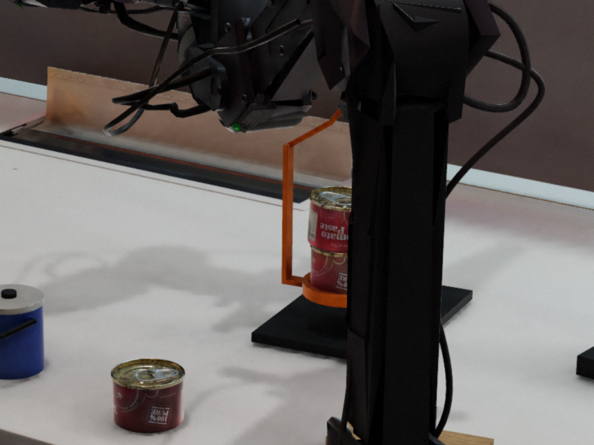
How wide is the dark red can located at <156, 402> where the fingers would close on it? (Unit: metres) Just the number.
0.05
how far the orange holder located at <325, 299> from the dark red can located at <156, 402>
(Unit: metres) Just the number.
0.21
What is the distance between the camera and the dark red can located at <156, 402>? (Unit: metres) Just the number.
1.71
